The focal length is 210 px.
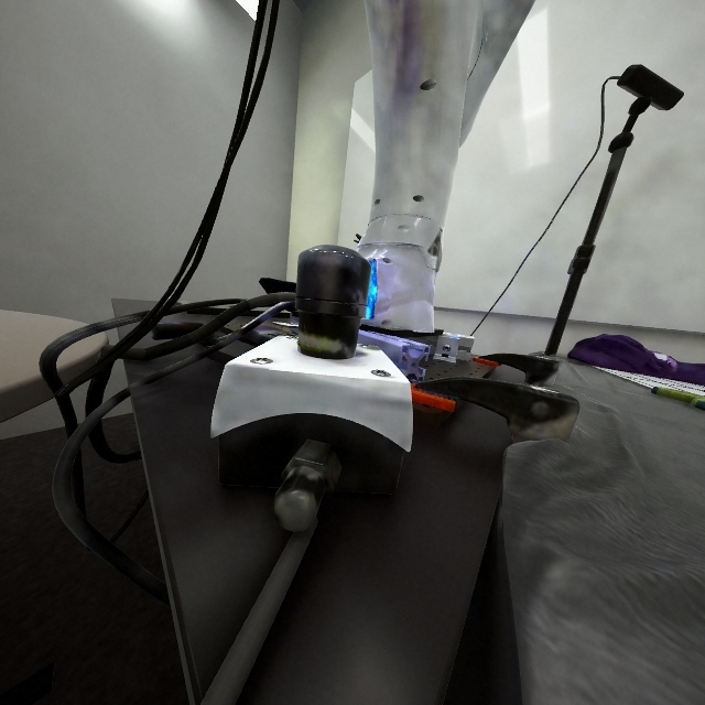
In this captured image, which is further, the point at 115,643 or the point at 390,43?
the point at 115,643

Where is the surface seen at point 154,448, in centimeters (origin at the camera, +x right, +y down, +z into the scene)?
(-9.9, 4.8, 10.6)

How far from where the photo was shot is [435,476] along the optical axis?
112 mm

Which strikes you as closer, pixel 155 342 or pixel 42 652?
pixel 155 342

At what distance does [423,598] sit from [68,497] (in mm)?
193

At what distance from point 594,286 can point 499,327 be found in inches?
10.75

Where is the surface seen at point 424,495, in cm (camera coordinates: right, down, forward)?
(3.4, 6.7, 9.9)

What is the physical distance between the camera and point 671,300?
584 mm

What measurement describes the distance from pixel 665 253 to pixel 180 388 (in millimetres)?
1121

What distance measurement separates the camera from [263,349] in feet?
0.34

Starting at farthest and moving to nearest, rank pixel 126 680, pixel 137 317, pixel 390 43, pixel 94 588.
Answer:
1. pixel 94 588
2. pixel 126 680
3. pixel 390 43
4. pixel 137 317

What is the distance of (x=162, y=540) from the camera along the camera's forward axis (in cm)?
7.0

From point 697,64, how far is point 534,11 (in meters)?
0.53

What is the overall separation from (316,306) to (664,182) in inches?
42.67

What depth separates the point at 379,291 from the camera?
271 mm

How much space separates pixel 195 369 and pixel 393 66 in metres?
0.37

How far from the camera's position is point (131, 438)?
109.1cm

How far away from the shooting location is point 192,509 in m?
0.08

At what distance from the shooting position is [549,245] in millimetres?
736

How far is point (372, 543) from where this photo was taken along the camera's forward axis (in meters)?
0.08

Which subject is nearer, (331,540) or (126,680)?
(331,540)

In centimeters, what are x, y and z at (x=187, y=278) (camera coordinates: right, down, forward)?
(-12.8, -5.8, 16.6)

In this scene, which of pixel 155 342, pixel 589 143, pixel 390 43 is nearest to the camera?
pixel 390 43
